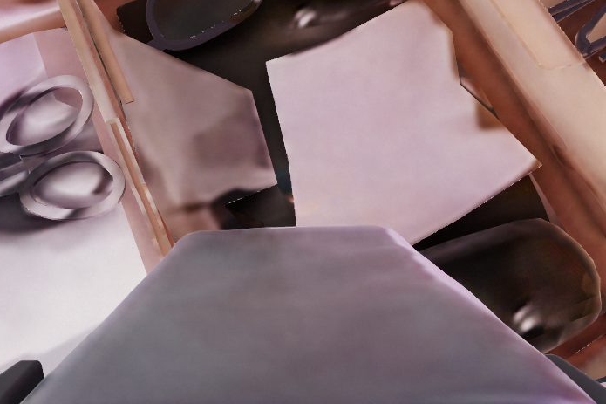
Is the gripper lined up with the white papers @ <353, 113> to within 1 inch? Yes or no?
No
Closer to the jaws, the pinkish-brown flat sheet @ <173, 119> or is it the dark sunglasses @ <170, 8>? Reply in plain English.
Of the pinkish-brown flat sheet @ <173, 119> and the dark sunglasses @ <170, 8>, the manipulator's fingertips sit nearer to the pinkish-brown flat sheet.
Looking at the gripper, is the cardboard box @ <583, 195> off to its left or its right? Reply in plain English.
Compared with the jaws, the cardboard box @ <583, 195> is off to the right.
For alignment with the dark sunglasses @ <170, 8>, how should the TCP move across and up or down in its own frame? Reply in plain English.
In the gripper frame, pointing the fingers straight at the dark sunglasses @ <170, 8> calls for a shift of 2.1 inches to the left and 0.7 inches down.
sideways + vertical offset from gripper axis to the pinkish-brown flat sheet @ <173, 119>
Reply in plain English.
The alignment correction needed for the pinkish-brown flat sheet @ <173, 119> in the gripper frame is 1.8 inches to the left and 1.9 inches down.
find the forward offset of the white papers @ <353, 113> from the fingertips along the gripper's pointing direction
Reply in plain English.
In the gripper's forward direction, the gap from the tips to the white papers @ <353, 113> measures 8.9 inches.
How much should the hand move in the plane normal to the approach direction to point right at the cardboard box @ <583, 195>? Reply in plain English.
To center the cardboard box @ <583, 195> on the tool axis, the gripper moves 5.6 inches to the right and 3.7 inches down.
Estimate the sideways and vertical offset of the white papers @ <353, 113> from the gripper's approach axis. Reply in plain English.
Aligning the claw with the white papers @ <353, 113> in gripper coordinates takes 1.2 inches to the right and 2.1 inches down.
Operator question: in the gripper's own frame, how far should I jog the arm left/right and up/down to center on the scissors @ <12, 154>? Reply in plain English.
The sideways and vertical offset from the gripper's axis to the scissors @ <12, 154> is 4.5 inches to the left and 2.5 inches down.
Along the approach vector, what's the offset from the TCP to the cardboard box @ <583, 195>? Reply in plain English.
Counting only the direction the gripper points, the cardboard box @ <583, 195> is ahead of the jaw tips by 9.0 inches.
